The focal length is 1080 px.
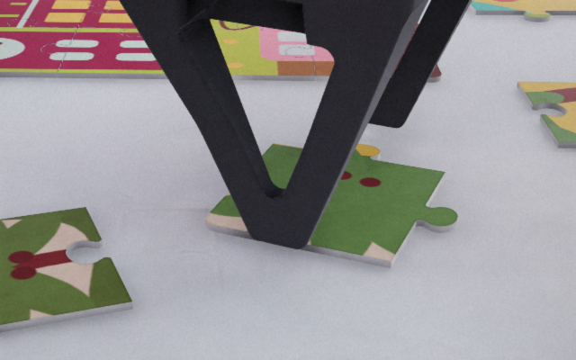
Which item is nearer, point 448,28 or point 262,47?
point 448,28

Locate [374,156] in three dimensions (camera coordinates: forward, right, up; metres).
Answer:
(0.324, 0.026, 0.007)

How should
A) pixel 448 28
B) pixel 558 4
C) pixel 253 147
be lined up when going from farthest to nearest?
pixel 558 4 → pixel 448 28 → pixel 253 147

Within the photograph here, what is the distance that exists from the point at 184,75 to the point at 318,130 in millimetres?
33

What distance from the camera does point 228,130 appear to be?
250 millimetres

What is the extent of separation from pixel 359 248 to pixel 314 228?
1.8cm

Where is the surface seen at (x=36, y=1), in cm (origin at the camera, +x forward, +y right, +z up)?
(45.9, -10.7, 7.6)

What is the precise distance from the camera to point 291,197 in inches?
10.02

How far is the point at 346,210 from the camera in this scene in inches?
11.46

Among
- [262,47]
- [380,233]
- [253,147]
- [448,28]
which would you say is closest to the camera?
[253,147]

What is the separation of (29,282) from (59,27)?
0.643ft

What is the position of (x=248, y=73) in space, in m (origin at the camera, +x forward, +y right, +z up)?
(0.385, -0.014, 0.038)

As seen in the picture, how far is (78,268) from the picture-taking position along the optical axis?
0.853 ft

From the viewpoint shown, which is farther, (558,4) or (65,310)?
(558,4)

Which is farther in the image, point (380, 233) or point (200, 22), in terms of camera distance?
point (380, 233)

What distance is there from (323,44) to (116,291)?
0.078 m

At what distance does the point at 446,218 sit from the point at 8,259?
0.374 feet

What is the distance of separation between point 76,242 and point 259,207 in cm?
4.9

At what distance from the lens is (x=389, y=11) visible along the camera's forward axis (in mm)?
208

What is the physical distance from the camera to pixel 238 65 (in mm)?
393

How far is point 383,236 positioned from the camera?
0.913ft

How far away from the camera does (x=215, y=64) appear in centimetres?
24.7

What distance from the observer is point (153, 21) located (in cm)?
23.3
